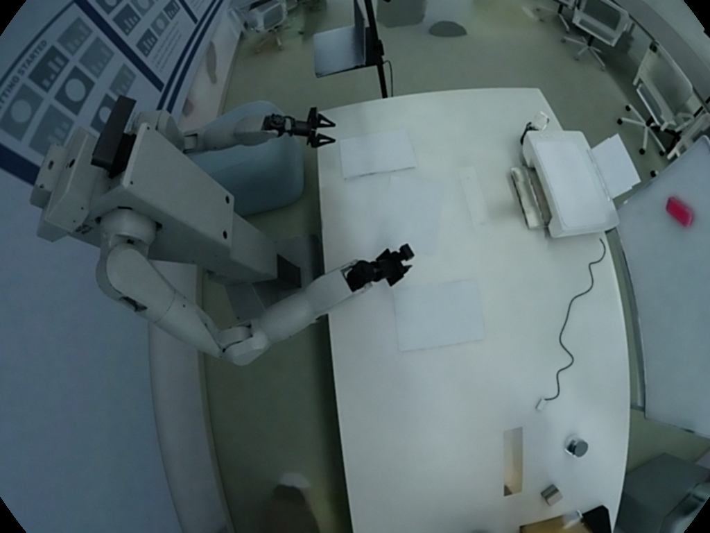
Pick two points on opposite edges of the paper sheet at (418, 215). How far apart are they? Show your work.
Actual size ≈ 20.7 cm
Edge pixels: (384, 210), (438, 218)
Size in the image = √((438 − 384)² + (218 − 210)²) = 55 px
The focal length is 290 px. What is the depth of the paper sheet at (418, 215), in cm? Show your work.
Depth = focal length × actual size ÷ size in the image = 290 × 20.7 ÷ 55 = 109.1 cm
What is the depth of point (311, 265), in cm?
164.4
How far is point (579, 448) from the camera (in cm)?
66.4
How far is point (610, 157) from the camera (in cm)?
75.2
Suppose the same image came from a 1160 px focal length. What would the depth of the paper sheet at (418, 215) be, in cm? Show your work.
Depth = focal length × actual size ÷ size in the image = 1160 × 20.7 ÷ 55 = 436.6 cm
